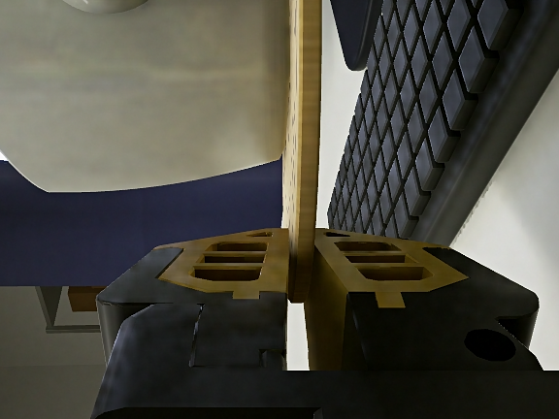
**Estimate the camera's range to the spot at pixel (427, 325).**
7.9 centimetres.

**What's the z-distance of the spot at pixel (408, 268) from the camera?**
10.1 centimetres.

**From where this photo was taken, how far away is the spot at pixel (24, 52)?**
11.8 centimetres.

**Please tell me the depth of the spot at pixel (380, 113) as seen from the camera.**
32.1 centimetres.

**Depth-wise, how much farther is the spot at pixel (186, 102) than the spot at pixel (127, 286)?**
3.9 centimetres.

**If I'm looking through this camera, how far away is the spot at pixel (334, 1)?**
49.5 centimetres.

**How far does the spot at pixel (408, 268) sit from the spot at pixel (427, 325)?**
2.3 centimetres.

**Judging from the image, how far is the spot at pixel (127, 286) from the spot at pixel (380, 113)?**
25.2 centimetres.

